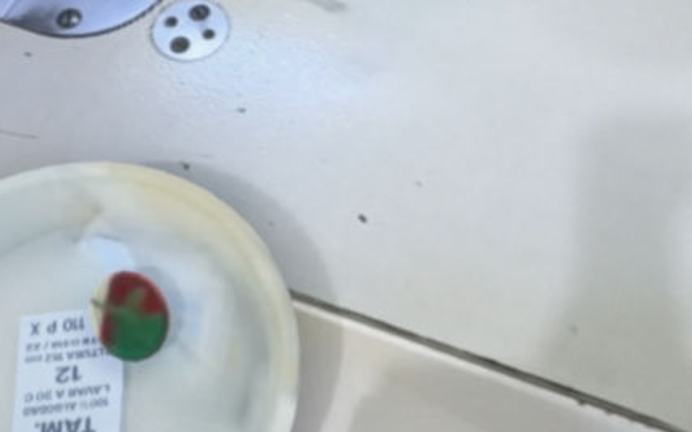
Operator: Give the depth of the surface at column 245, row 360 relative to the camera.
Robot: Approximately 15.5cm.
Operator: Compute the depth of the small white label at column 58, row 355 in camera coordinates.
Robot: Approximately 15.6cm.
Operator: I need to know: is the surface at column 592, row 249 over 8.2cm from the camera?
Robot: Yes.
Operator: Tell me the distance from the viewpoint to the surface at column 178, row 250.
Robot: Approximately 16.9cm.
